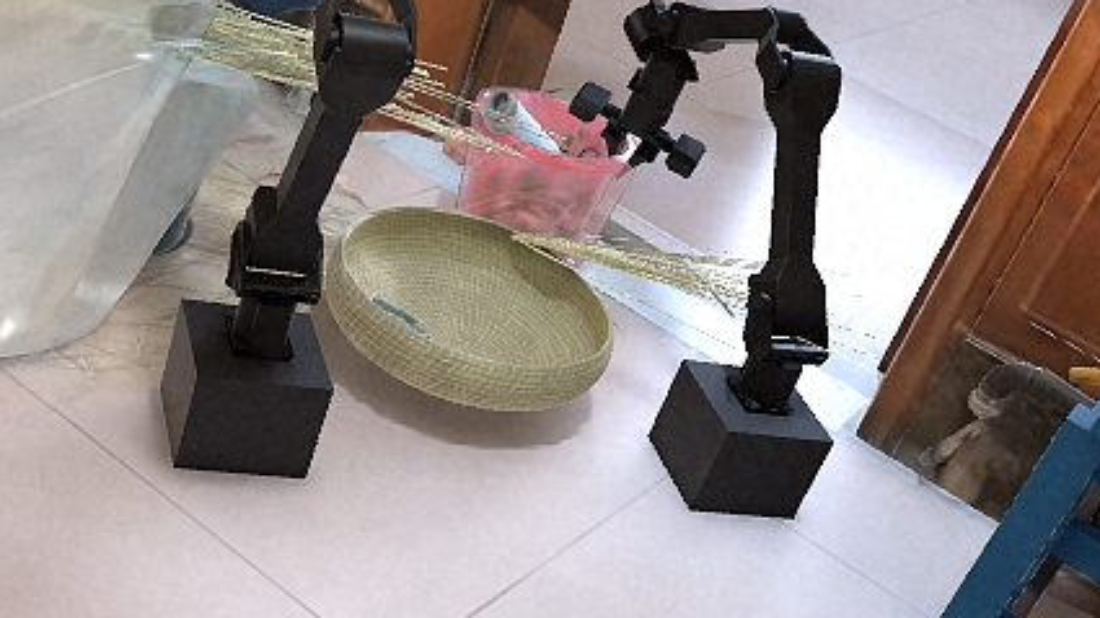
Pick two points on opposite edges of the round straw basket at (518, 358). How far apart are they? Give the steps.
Physical span: about 34.2 cm
Edge pixels: (329, 263), (610, 357)
Apparent span = sqrt((610 - 329)^2 + (357 - 263)^2) = 296 px
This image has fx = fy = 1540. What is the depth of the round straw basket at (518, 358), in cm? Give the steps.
Depth = focal length * physical span / apparent span = 1540 * 34.2 / 296 = 177.9 cm
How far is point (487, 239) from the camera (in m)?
1.985
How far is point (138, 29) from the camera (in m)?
1.682
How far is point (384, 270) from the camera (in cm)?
193.7
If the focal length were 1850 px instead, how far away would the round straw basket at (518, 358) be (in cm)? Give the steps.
Depth = focal length * physical span / apparent span = 1850 * 34.2 / 296 = 213.8 cm
